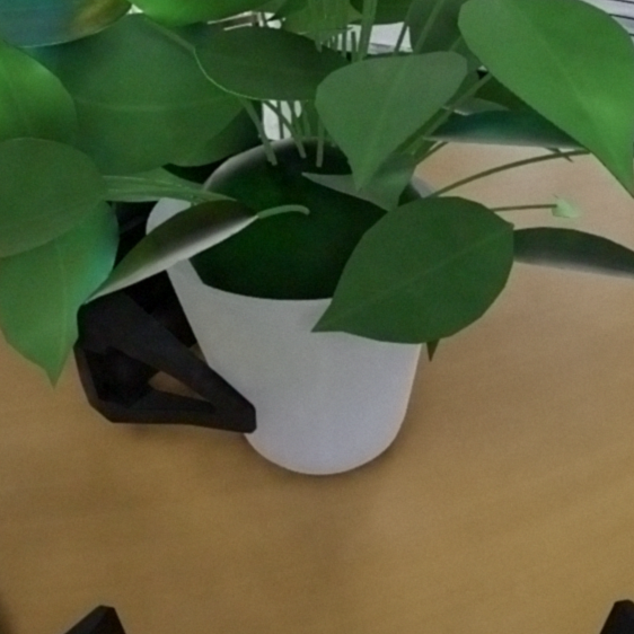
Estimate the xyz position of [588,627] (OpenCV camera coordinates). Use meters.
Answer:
(0.095, 0.117, 0.174)

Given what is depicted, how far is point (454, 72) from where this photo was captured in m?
0.106

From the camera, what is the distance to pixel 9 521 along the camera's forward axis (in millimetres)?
218

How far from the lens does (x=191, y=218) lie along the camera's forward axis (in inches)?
6.13

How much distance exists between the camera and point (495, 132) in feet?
0.552

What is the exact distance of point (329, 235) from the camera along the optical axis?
0.171 meters

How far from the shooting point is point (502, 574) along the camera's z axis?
19.7 centimetres

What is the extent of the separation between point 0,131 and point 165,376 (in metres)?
0.181

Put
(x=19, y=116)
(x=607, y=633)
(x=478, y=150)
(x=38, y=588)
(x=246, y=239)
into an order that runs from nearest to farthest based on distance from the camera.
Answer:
(x=607, y=633)
(x=19, y=116)
(x=246, y=239)
(x=38, y=588)
(x=478, y=150)

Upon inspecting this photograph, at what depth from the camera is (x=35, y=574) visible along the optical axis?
0.199m

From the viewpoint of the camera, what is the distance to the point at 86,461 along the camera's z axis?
24.8cm

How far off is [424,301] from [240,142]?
0.118m

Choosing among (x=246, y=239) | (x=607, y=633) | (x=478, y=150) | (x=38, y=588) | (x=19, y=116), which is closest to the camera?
(x=607, y=633)

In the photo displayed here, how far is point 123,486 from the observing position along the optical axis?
0.238 metres

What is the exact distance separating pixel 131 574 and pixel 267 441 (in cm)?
7.7

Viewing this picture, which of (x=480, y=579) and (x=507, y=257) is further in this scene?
(x=480, y=579)

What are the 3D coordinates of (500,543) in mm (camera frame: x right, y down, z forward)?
(70, 91, 209)

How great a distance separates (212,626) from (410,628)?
0.227 ft

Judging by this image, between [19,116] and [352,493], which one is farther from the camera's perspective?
[352,493]

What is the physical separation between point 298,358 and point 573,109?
11.3 centimetres

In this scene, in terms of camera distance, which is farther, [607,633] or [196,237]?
[196,237]

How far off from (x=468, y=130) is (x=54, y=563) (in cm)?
22.6

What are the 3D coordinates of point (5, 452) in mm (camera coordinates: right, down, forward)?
(-151, 70, 249)
